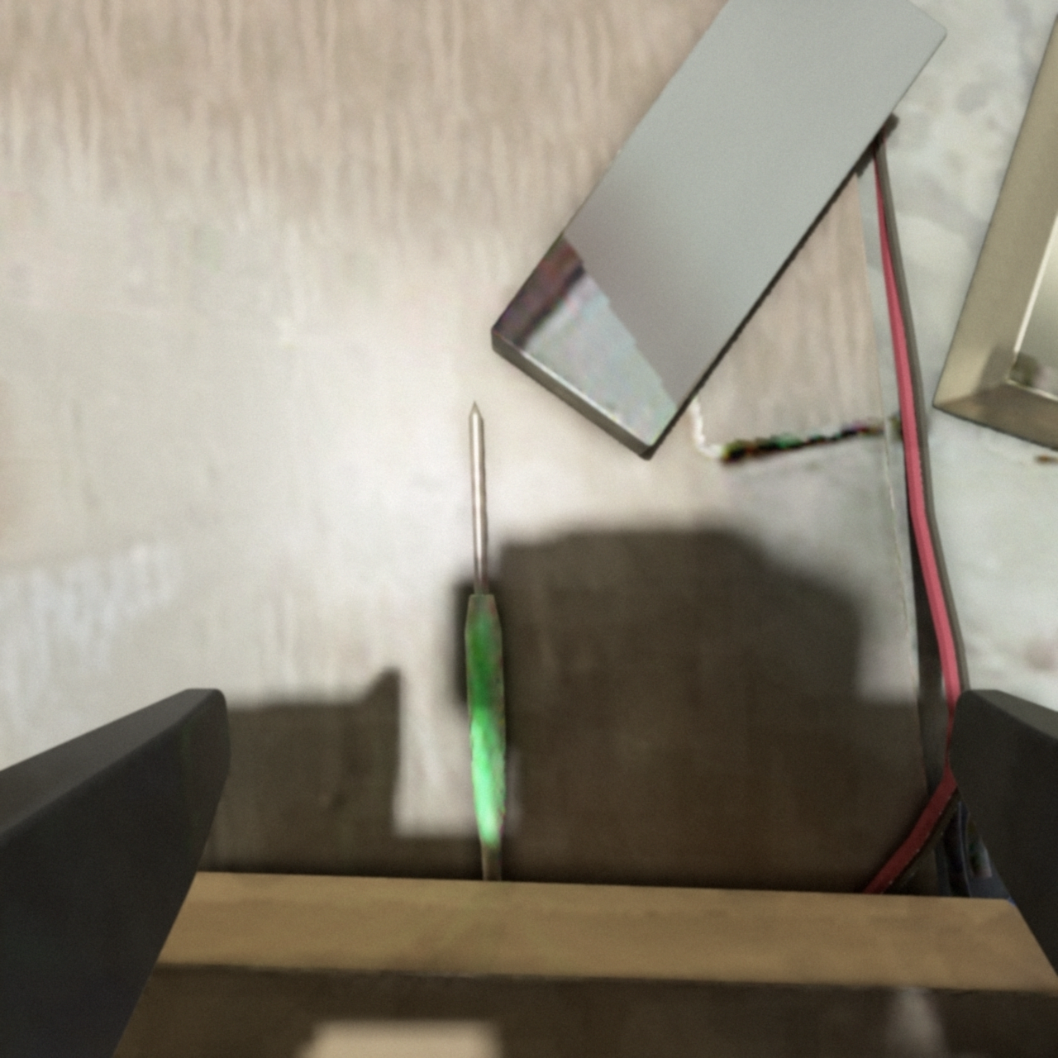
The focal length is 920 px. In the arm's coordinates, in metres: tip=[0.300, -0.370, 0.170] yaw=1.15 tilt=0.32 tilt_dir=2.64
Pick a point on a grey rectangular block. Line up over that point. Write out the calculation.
Grey rectangular block: pixel (798, 67)
Going straight down, the gripper lands at: (549, 642)
Offset right in the picture ≈ 0.051 m
Offset up in the picture ≈ 0.123 m
Picture right, in the arm's axes = (cos(yaw), sin(yaw)) = (cos(1.15), sin(1.15)) = (0.408, 0.913)
Picture up, in the arm's axes = (-sin(yaw), cos(yaw)) = (-0.913, 0.408)
Move = offset right * picture right + offset up * picture up = 0.051 * (0.408, 0.913) + 0.123 * (-0.913, 0.408) = (-0.091, 0.097) m
Target = tip + move = (0.300, -0.370) + (-0.091, 0.097) = (0.209, -0.273) m
Length of the move = sqrt((-0.091)^2 + 0.097^2) = 0.133 m
Lined up before the move (within 0.02 m)? 0.133 >= 0.02, so no
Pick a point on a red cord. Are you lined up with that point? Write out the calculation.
Red cord: pixel (945, 619)
Going straight down, the gripper lands at: (549, 642)
Offset right in the picture ≈ 0.092 m
Offset up in the picture ≈ 0.004 m
Picture right, in the arm's axes = (cos(yaw), sin(yaw)) = (cos(1.15), sin(1.15)) = (0.408, 0.913)
Picture up, in the arm's axes = (-sin(yaw), cos(yaw)) = (-0.913, 0.408)
Move = offset right * picture right + offset up * picture up = 0.092 * (0.408, 0.913) + 0.004 * (-0.913, 0.408) = (0.034, 0.086) m
Target = tip + move = (0.300, -0.370) + (0.034, 0.086) = (0.334, -0.284) m
Length of the move = sqrt(0.034^2 + 0.086^2) = 0.092 m
Lined up (within 0.02 m)? 0.092 >= 0.02, so no
